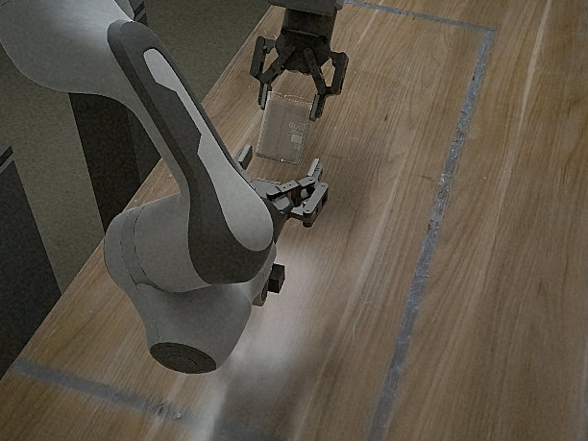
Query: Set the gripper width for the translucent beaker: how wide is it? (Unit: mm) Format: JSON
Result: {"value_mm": 69}
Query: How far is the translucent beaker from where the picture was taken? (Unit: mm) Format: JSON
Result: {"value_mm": 1066}
